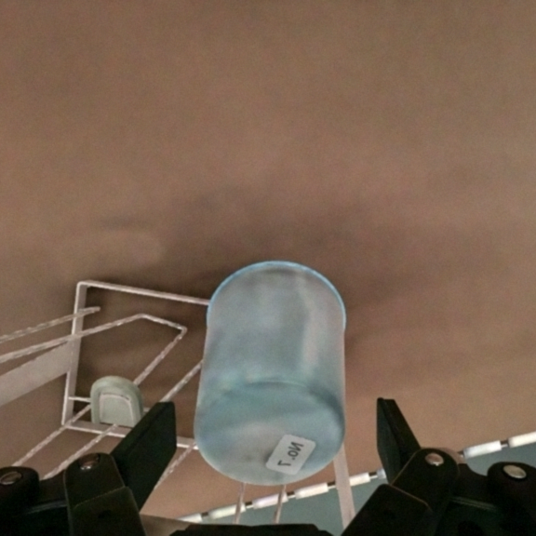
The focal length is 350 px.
- the light blue cup at pixel 299,349 aperture needed: 6.9 centimeters
- the light blue cup at pixel 299,349 span: 11.6 centimeters
- depth to the light blue cup at pixel 299,349: 15.8 centimeters
